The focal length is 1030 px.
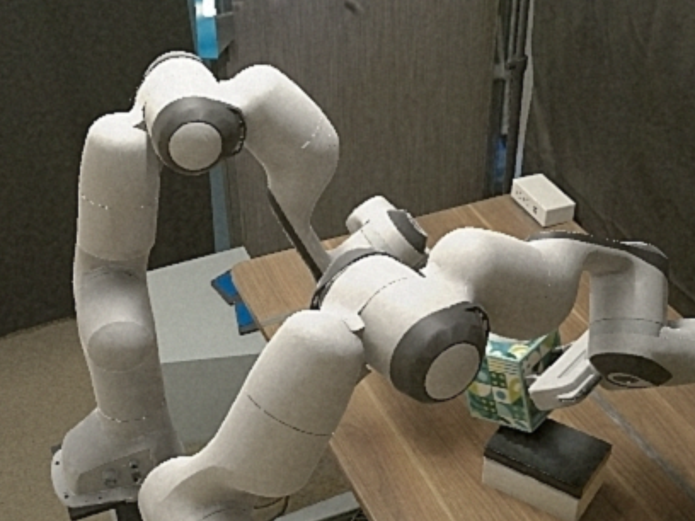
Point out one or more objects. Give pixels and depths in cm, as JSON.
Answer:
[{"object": "white power outlet box", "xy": [539, 193], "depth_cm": 228.6}]

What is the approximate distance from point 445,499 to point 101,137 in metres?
0.781

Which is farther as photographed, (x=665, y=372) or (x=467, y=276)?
(x=665, y=372)

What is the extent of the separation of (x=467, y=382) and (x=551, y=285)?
0.557ft

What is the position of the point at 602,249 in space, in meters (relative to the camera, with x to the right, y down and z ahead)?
(0.310, -0.013, 1.299)

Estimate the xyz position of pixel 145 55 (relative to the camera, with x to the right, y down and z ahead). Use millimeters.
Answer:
(-596, -606, 3040)

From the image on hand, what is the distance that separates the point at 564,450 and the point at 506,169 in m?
0.973

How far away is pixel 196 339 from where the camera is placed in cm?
285.0

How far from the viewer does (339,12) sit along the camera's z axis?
3291 mm

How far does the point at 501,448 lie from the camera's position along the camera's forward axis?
5.307ft

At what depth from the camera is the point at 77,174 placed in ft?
10.268

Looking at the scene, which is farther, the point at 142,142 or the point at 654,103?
the point at 654,103

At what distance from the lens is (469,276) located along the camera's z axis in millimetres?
1108

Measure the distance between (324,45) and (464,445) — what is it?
74.61 inches

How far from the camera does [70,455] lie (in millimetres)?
1628

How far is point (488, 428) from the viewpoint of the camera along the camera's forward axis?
177.1 centimetres

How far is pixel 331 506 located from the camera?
271.4 centimetres

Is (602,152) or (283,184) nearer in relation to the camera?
(283,184)
